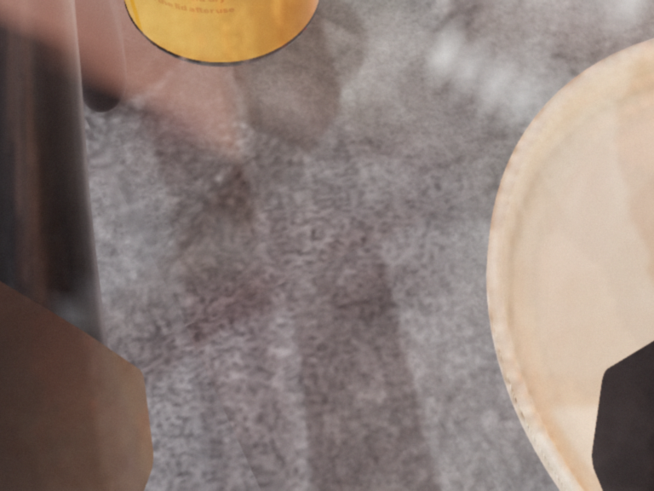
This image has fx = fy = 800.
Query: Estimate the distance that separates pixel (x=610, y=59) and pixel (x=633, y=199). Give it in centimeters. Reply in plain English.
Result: Going straight from pixel (x=610, y=59) to pixel (x=633, y=199) covers 4 cm.
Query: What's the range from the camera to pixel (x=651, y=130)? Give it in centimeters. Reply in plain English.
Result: Along the camera's viewing axis, pixel (x=651, y=130) is 25 cm out.
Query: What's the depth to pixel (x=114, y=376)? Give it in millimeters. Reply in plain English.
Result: The camera sees pixel (x=114, y=376) at a depth of 72 mm.
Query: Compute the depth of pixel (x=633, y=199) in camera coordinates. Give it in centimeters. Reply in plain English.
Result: Pixel (x=633, y=199) sits 24 cm from the camera.
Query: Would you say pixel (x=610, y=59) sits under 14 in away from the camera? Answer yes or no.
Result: Yes
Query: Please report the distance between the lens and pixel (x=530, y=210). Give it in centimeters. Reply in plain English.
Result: The camera sees pixel (x=530, y=210) at a depth of 24 cm.
